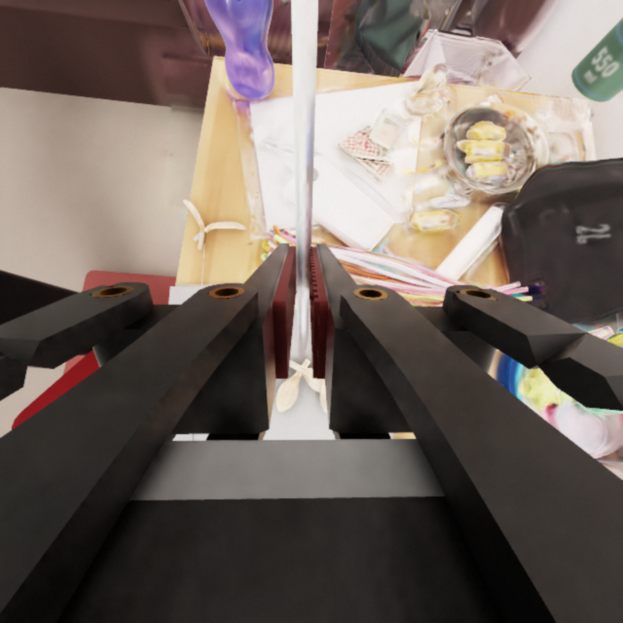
How far forward of the tool tip is the purple container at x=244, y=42, along the tool axis?
Around 31.4 cm.
Relative to the hand, does the purple container fall on the left or right?
Left.
Would the jaws have to travel up or down in the wrist-cam image to be aimed directly at the purple container?
Up.
